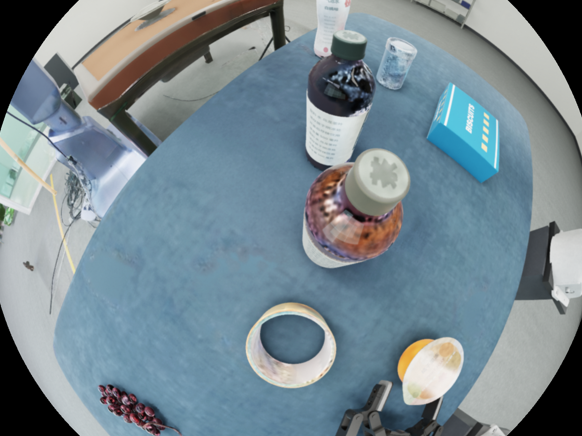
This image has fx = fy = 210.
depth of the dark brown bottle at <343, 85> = 5.8 inches
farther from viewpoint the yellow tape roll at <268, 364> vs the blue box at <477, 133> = The blue box
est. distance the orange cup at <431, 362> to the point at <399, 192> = 8.6 inches
